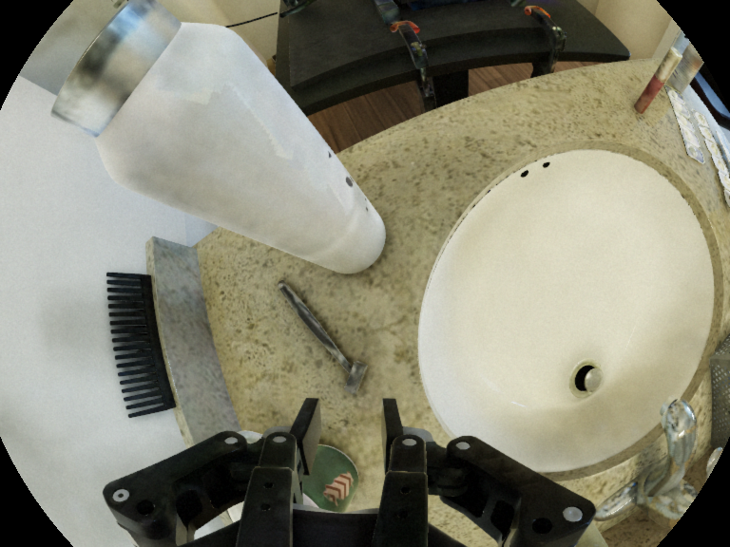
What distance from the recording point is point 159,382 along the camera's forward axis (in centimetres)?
21.4

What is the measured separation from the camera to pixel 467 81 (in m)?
0.456

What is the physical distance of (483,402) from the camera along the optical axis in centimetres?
30.8

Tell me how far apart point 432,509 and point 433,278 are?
24.6 cm

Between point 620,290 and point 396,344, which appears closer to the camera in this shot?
point 396,344

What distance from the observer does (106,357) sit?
0.572ft

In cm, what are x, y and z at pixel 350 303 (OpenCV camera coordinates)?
(-1.4, 2.8, 26.0)

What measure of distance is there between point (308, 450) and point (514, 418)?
326mm

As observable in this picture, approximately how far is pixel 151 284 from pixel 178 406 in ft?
0.461

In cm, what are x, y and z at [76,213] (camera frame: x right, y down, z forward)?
(-31.3, -6.6, 17.5)

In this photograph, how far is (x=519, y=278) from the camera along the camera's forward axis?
345mm

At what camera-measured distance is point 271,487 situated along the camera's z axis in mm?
56

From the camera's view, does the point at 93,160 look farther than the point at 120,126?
Yes

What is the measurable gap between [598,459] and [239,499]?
0.344 metres

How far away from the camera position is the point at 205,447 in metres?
0.071

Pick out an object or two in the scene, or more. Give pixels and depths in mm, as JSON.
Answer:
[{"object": "tall white bottle", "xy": [139, 103], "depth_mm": 47}, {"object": "dark grey razor", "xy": [353, 384], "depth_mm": 235}, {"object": "black comb", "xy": [147, 319], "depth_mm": 231}]

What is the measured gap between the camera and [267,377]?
0.903ft

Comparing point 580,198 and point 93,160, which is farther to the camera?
point 580,198
